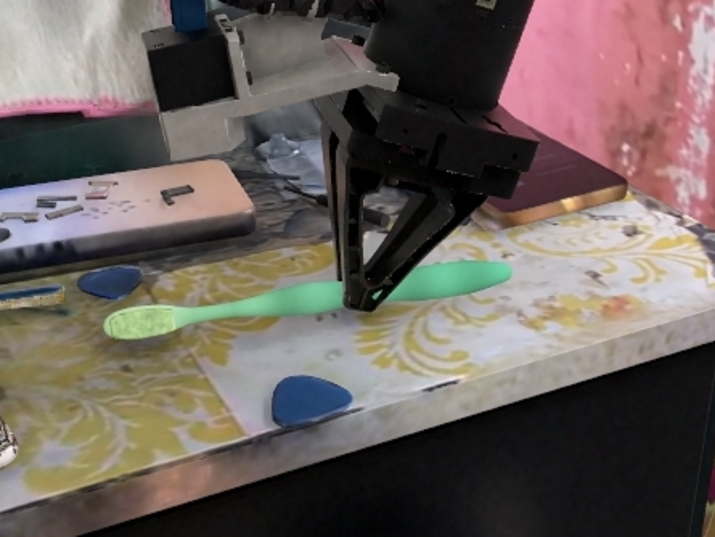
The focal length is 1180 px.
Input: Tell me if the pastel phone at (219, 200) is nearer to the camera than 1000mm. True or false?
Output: true
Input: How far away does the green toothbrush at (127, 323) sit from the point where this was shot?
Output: 480mm
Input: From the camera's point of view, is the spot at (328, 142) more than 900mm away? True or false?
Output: false
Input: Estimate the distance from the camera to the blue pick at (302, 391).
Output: 461mm
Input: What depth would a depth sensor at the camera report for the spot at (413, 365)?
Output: 482mm
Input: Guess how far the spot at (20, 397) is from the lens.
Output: 463mm
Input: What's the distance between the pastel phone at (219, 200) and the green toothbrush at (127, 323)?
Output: 133mm
